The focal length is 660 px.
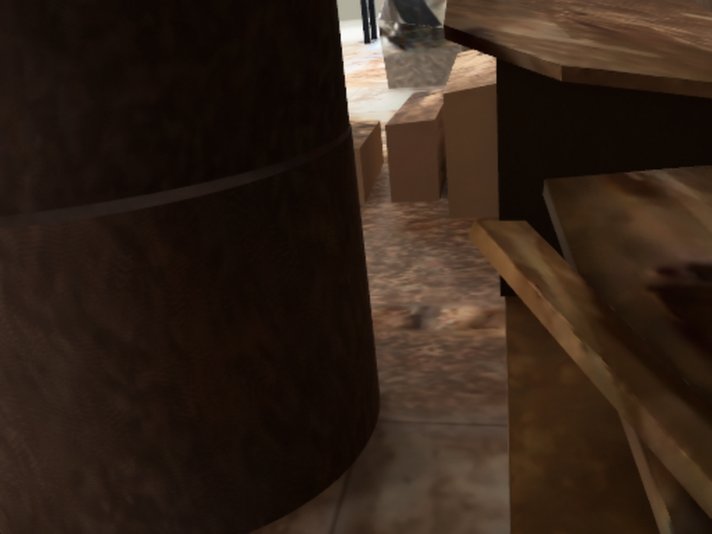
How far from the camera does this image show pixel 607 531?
0.403 m

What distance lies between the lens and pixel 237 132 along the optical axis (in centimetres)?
47.5

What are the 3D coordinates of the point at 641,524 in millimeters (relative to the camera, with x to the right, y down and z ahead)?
(175, 158, 405)

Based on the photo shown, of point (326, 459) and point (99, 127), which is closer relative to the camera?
point (99, 127)

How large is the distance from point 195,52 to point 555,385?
37.7 centimetres

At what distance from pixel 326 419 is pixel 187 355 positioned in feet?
0.495

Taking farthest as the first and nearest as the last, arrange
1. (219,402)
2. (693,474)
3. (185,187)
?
(219,402)
(185,187)
(693,474)

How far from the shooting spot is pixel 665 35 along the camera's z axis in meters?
0.617

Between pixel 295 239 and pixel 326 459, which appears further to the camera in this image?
pixel 326 459

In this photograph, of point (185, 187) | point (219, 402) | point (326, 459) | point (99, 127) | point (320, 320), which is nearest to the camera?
point (99, 127)

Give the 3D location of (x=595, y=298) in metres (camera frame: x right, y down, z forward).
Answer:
(0.146, 0.019, 0.404)

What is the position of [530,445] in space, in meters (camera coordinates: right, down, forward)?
(0.127, 0.130, 0.481)

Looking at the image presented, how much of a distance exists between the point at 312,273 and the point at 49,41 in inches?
9.49

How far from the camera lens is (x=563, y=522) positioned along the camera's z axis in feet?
1.357

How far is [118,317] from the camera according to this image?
454mm

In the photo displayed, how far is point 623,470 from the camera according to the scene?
448 millimetres

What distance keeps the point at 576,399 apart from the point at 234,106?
345mm

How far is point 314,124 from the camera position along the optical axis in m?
0.529

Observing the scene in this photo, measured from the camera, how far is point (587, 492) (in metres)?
0.434

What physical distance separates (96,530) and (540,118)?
520mm

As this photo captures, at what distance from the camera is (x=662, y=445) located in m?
0.320

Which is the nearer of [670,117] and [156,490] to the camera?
[156,490]

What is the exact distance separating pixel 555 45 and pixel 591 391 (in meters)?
0.285
